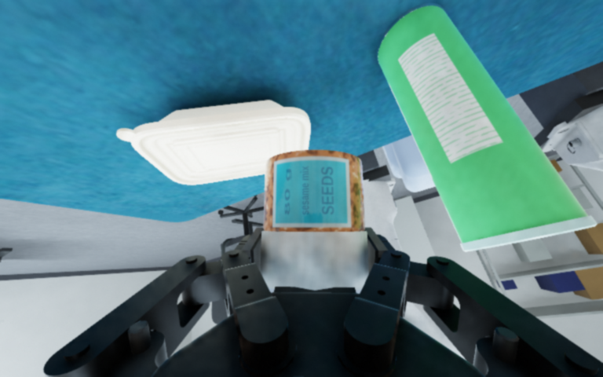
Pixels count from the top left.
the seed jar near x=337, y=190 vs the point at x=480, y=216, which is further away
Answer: The point at x=480, y=216.
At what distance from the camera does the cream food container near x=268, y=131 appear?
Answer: 24.6 cm.
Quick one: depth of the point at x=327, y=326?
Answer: 6.7 cm.
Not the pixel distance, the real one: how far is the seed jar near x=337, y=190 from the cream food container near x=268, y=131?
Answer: 15.5 cm.
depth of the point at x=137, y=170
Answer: 34.3 cm.
